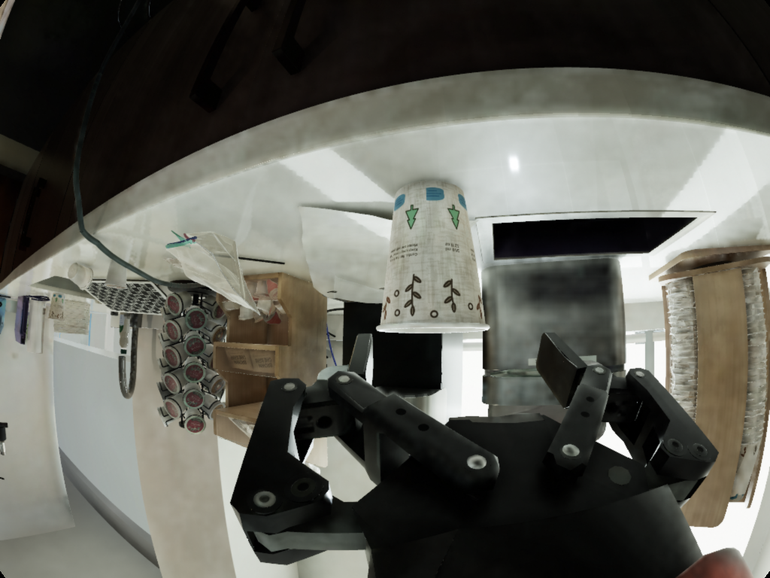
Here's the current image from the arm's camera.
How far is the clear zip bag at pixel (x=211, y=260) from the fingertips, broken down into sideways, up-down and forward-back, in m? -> In gripper coordinates, the offset from the fingertips to the clear zip bag at pixel (x=211, y=260) is 0.207m to the left, 0.017m up and 0.124m forward.
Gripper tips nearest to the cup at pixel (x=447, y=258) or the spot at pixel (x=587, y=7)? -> Between the cup at pixel (x=447, y=258) and the spot at pixel (x=587, y=7), the closer to the fingers is the cup at pixel (x=447, y=258).
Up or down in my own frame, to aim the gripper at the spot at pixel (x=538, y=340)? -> To aim directly at the spot at pixel (x=538, y=340), the end effector must shift, in its own frame, down.
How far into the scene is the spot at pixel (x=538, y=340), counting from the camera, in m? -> From the lens, the spot at pixel (x=538, y=340) is about 0.452m away.
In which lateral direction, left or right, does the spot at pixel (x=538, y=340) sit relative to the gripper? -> With the gripper as reference, the spot at pixel (x=538, y=340) sits to the right.
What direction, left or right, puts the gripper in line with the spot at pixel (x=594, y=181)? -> In the photo, the spot at pixel (x=594, y=181) is found to the right of the gripper.
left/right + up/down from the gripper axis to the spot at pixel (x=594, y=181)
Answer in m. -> To line the gripper up with the spot at pixel (x=594, y=181) in its own frame, it should move 0.131m to the right and 0.095m up.
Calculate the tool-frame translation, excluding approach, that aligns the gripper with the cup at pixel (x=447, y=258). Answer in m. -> The sideways and vertical offset from the gripper's axis to the cup at pixel (x=447, y=258) is 0.006m to the right and 0.029m up.
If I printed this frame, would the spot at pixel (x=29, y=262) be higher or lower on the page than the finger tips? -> In the frame, the spot at pixel (x=29, y=262) appears higher than the finger tips.
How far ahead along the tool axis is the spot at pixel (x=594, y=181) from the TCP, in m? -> Moving straight along its axis, the tool tip reaches the level of the spot at pixel (x=594, y=181) after 0.086m.
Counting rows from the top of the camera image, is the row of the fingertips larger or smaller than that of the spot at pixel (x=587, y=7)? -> The row number is larger for the fingertips.
